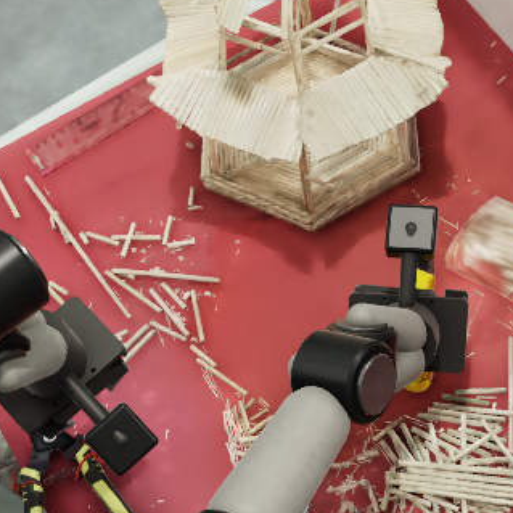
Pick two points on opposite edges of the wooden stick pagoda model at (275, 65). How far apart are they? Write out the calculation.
Physical size ≈ 26.5 cm
Endpoints: (162, 65), (451, 65)
Size in pixels = 451 - 162 = 289 px
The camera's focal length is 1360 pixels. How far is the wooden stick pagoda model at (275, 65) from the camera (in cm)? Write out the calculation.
Depth = focal length × physical size / size in pixels = 1360 × 26.5 / 289 = 124.7 cm
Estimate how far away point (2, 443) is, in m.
2.025
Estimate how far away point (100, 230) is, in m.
1.339
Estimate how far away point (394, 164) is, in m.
1.331
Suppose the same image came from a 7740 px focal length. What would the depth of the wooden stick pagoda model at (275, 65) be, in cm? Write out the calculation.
Depth = focal length × physical size / size in pixels = 7740 × 26.5 / 289 = 709.7 cm
